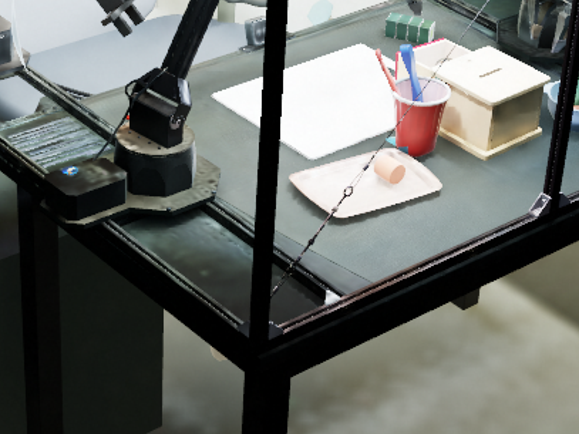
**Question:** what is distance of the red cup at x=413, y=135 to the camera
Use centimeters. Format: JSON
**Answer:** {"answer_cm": 285}

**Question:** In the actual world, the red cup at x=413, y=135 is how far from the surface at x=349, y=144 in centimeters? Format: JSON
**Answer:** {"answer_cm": 12}

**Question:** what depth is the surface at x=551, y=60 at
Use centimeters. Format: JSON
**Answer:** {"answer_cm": 318}

